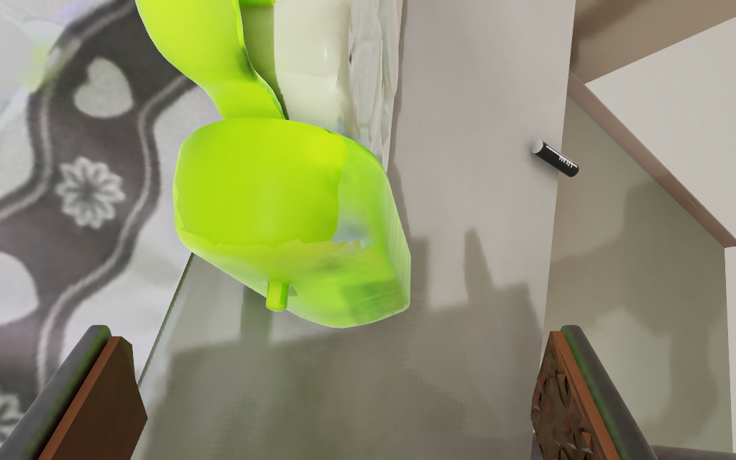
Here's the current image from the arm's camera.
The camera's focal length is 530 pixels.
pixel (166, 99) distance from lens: 8.1 inches
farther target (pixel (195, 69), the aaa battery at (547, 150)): the aaa battery at (547, 150)
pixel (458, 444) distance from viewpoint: 10.5 inches
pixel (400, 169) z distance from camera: 11.0 inches
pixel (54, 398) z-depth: 3.5 inches
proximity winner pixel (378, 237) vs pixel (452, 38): pixel (378, 237)
